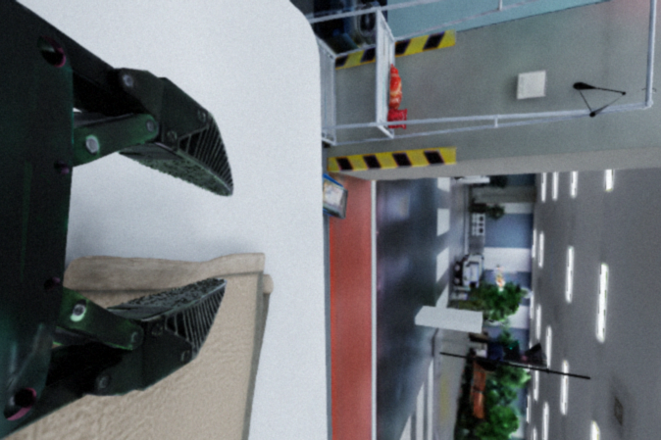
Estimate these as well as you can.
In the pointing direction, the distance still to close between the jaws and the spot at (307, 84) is sixteen centimetres.
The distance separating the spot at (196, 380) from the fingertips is eleven centimetres.
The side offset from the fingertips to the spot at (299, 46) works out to one centimetre right.
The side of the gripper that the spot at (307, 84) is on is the right.
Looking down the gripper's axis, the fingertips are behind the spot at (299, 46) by fourteen centimetres.
